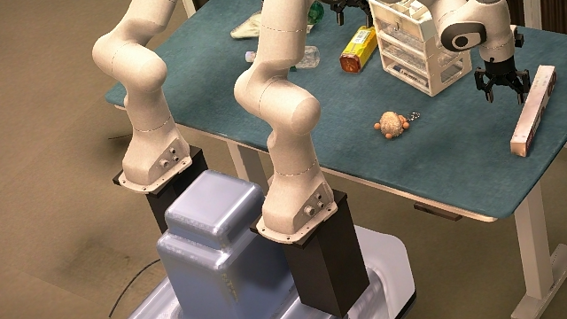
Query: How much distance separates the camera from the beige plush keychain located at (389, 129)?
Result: The depth of the beige plush keychain located at (389, 129) is 3.19 metres.
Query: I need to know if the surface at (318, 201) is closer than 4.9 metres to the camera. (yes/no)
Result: Yes
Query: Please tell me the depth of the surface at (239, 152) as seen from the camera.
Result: The surface at (239, 152) sits 4.02 metres from the camera.
